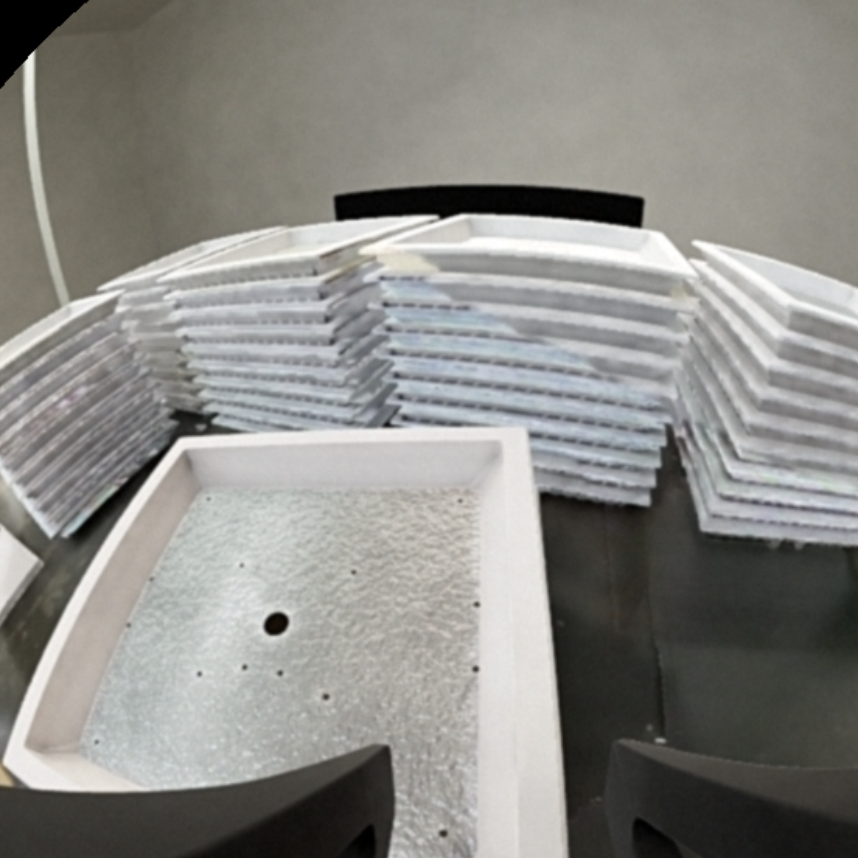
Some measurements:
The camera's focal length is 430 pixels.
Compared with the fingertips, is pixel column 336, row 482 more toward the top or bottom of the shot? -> Pixel column 336, row 482 is closer to the top edge than the fingertips.
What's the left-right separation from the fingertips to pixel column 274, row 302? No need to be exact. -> Approximately 16 cm to the left.
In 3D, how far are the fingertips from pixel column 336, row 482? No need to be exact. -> Around 17 cm, I'd say.
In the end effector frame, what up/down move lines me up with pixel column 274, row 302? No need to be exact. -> Roughly 20 cm up.
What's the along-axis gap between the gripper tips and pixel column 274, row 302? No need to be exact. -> Approx. 21 cm.
